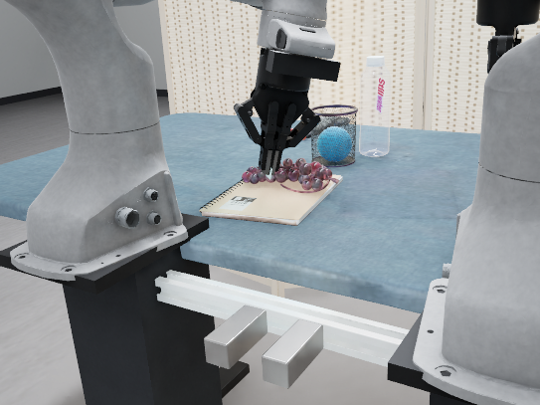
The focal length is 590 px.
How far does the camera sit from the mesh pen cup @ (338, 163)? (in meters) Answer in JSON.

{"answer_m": 1.034}

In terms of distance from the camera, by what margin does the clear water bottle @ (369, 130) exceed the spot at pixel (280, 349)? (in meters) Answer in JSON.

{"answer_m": 0.492}

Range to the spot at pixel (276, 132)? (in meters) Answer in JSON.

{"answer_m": 0.851}

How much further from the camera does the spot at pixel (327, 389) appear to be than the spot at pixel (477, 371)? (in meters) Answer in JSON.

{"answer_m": 1.184}

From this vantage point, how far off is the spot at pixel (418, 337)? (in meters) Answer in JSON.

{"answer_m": 0.492}

